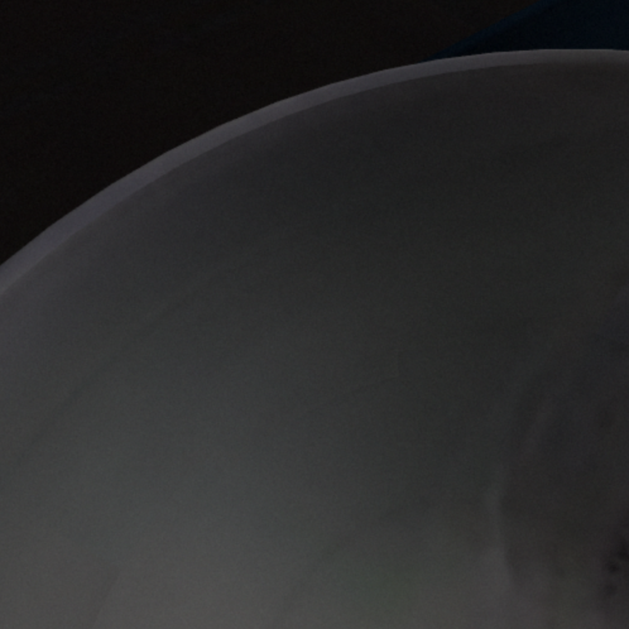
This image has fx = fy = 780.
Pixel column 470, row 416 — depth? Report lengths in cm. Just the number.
10.2
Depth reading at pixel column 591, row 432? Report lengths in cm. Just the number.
9.8
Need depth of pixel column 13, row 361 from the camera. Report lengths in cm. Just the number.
7.1
